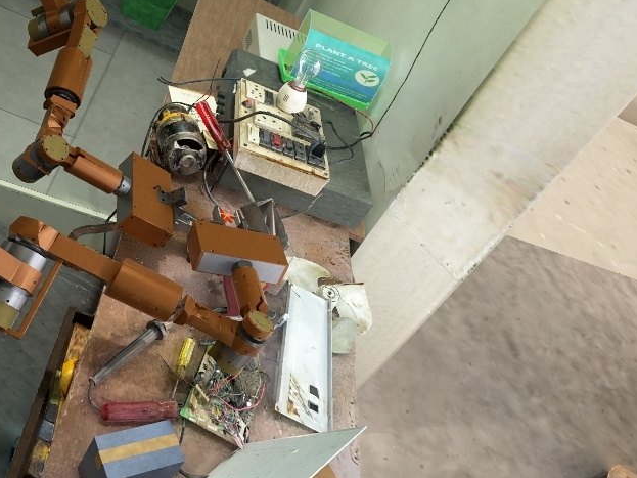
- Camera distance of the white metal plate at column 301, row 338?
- Estimated at 1.216 m.
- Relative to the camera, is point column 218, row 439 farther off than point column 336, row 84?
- no
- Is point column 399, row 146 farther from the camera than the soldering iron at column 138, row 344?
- yes
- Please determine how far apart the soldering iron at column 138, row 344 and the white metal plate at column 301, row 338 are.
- Straight line: 0.299 m.
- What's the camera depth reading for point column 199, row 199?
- 1.393 m or so.
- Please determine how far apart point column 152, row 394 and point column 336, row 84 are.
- ~0.994 m
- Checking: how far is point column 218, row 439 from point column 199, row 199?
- I get 0.537 m.
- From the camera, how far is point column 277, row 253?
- Roughly 1.151 m from the viewpoint.
